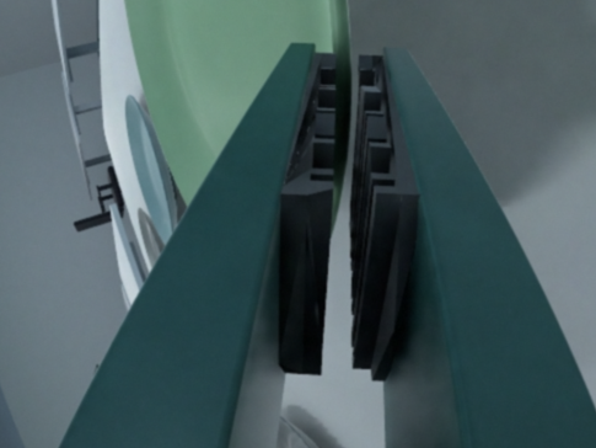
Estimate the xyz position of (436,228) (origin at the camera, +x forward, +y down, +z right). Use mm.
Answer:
(33, 0, 10)

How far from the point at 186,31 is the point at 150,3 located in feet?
0.132

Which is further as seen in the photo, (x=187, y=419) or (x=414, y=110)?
(x=414, y=110)

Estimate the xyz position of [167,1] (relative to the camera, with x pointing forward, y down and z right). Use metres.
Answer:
(0.183, -0.094, -0.057)

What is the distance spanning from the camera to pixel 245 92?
5.51 inches

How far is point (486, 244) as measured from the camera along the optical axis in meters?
0.031

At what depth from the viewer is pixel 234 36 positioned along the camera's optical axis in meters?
0.135

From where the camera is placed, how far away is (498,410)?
0.069 feet

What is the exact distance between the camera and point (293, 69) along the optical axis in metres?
0.060

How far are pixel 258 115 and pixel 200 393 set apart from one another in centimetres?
3.3

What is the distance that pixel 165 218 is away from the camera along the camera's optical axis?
0.574 m

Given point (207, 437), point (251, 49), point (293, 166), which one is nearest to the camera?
point (207, 437)

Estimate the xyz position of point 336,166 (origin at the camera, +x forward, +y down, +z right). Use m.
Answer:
(0.079, -0.010, 0.006)

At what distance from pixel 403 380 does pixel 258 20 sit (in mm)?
104

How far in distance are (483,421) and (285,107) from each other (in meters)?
0.038

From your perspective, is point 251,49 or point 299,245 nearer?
point 299,245

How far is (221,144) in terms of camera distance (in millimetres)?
177

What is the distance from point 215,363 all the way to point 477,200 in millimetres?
24

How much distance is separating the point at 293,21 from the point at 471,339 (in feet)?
0.305

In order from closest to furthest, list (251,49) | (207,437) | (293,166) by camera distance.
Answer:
(207,437), (293,166), (251,49)

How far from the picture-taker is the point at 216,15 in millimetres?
142

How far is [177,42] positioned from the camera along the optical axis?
0.188 meters

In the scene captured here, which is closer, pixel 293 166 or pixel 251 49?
pixel 293 166
